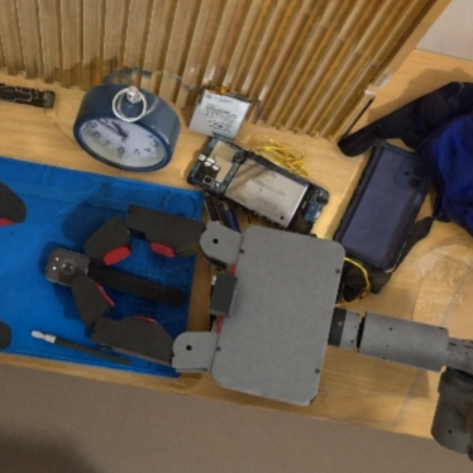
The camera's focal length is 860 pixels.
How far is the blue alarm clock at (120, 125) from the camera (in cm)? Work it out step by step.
Real size ≈ 11.4 cm
Edge pixels: (78, 111), (176, 144)
Apparent size = √((176 − 78)² + (144 − 111)²) = 103 px
Distance = focal length × real size / apparent size = 860 × 11.4 / 103 = 95.2 cm
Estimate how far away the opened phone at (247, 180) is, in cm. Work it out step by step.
Real size ≈ 16.4 cm
Edge pixels: (199, 156), (319, 216)
Apparent size = √((319 − 199)² + (216 − 156)²) = 134 px
Distance = focal length × real size / apparent size = 860 × 16.4 / 134 = 105.3 cm
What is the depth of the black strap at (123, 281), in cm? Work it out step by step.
Real size ≈ 11.9 cm
Edge pixels: (86, 271), (184, 300)
Apparent size = √((184 − 86)² + (300 − 271)²) = 102 px
Distance = focal length × real size / apparent size = 860 × 11.9 / 102 = 100.3 cm
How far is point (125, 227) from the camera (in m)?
0.957
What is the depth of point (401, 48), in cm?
85.6
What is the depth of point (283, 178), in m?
1.061
